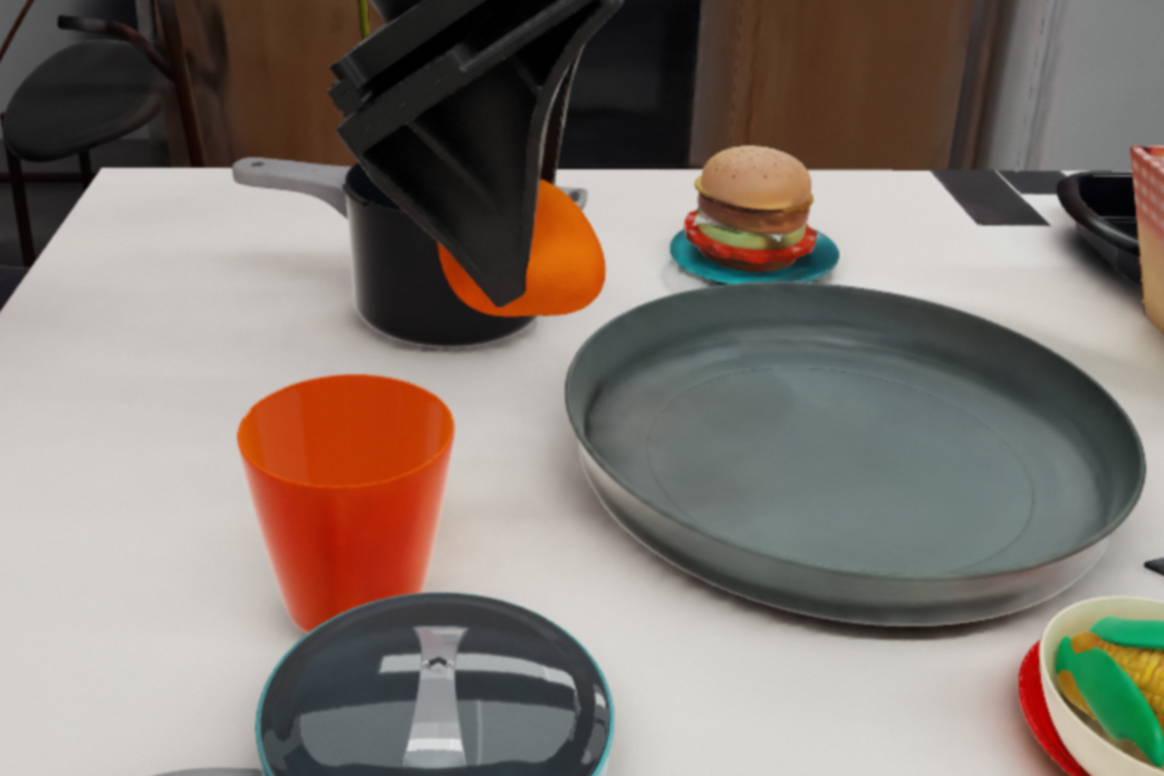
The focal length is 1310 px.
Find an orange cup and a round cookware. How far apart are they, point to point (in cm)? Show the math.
Orange cup: at (353, 478), depth ≈ 52.0 cm
Round cookware: at (347, 735), depth ≈ 40.0 cm
Difference across the image ≈ 6.0 cm
Depth difference = 52.0 - 40.0 = 12.0 cm
Distance = √(difference across the image² + depth difference²) = √(6.0² + 12.0²) = 13.4 cm
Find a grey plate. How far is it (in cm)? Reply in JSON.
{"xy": [709, 395], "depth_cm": 64.6}
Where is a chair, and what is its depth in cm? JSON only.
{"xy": [111, 77], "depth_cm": 217.7}
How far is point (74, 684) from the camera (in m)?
0.464
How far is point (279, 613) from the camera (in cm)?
50.1
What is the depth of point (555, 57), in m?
0.410
